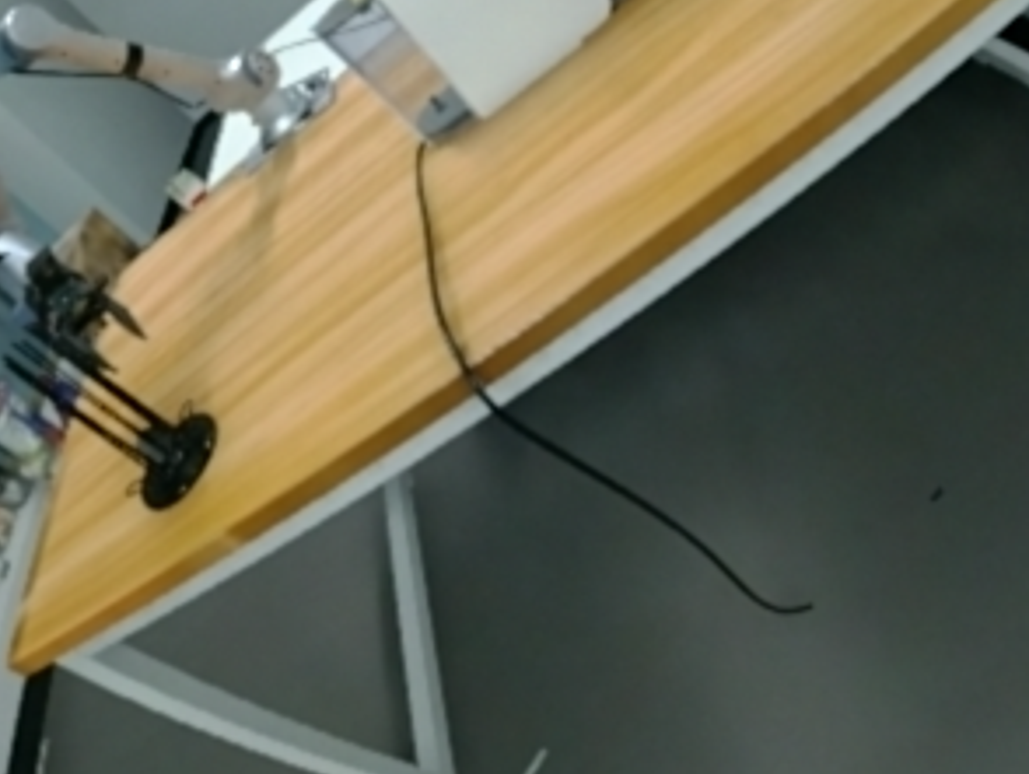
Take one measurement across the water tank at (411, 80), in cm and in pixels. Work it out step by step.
True size ~ 18.1 cm
Edges: (334, 3), (461, 131)
Apparent size = sqrt((461 - 334)**2 + (131 - 3)**2) = 180 px
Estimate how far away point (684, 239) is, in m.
0.493
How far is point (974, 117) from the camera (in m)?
1.196
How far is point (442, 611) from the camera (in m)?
1.352
